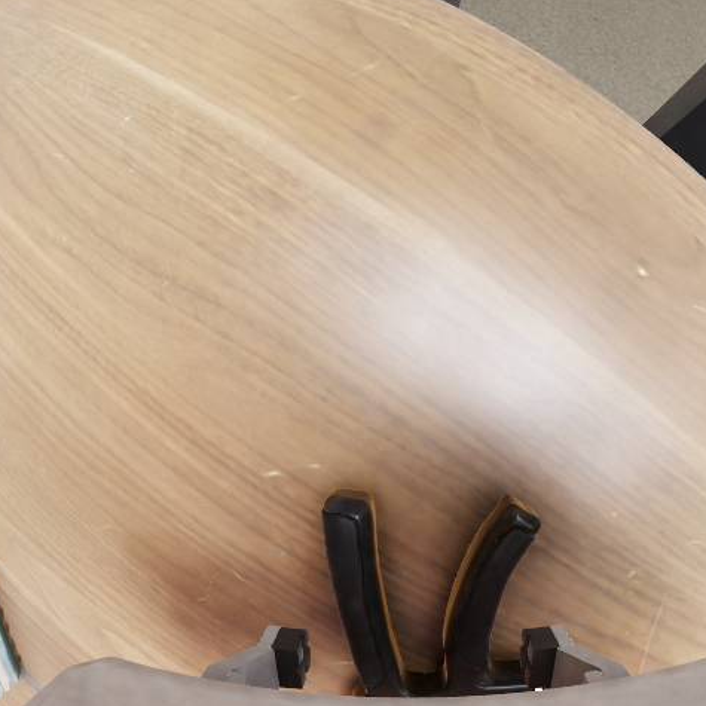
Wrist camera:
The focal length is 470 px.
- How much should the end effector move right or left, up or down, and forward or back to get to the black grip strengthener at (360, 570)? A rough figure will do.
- 1 in left; 1 in up; 0 in forward
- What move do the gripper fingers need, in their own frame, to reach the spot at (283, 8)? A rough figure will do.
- 3 in left; 11 in up; 1 in forward
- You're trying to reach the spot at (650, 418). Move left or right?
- right
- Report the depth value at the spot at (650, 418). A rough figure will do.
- approx. 7 in
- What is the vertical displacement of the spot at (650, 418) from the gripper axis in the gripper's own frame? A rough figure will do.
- 3 in up
